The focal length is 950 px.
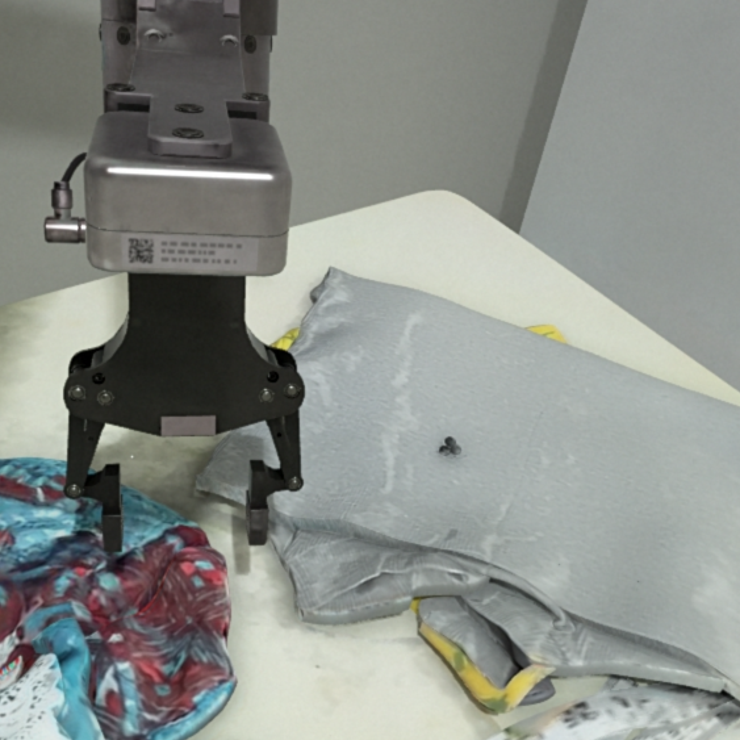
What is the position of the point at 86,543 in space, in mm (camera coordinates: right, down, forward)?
(-131, 80, 437)

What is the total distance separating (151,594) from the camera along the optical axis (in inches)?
17.22

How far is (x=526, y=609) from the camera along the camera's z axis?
0.446 metres

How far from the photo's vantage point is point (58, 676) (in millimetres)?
375

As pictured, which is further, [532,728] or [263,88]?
[532,728]

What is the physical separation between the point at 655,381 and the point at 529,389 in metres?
0.087

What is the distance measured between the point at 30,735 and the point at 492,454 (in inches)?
11.19

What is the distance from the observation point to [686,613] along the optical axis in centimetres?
45.6

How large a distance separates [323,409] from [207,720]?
196 millimetres

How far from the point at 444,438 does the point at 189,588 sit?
17.6cm

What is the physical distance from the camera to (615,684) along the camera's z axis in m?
0.446

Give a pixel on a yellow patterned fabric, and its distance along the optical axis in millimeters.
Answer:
(523,684), 418 millimeters

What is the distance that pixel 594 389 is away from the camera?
0.598 metres

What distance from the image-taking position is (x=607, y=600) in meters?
0.460

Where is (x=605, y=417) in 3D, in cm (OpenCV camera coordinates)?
(14.4, 2.9, 57.8)

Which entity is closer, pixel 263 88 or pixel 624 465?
pixel 263 88

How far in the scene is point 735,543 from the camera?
50.5 centimetres

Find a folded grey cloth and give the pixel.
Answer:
[618, 542]

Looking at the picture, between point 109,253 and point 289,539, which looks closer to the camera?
point 109,253
